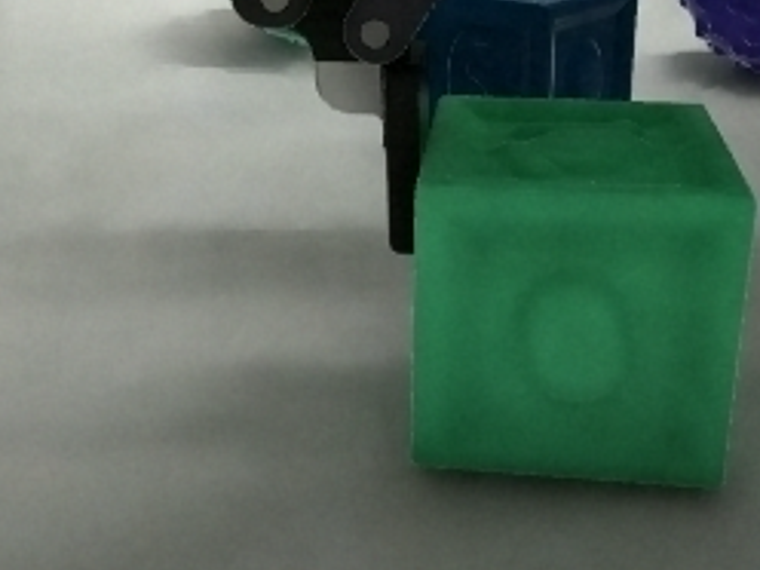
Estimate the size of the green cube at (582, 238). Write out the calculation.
Actual size ≈ 7.3 cm
Endpoints: (565, 477), (593, 101)
Apparent size = √((593 − 565)² + (477 − 101)²) = 377 px
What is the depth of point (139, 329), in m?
0.249
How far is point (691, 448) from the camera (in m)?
0.190
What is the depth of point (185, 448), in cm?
20.5
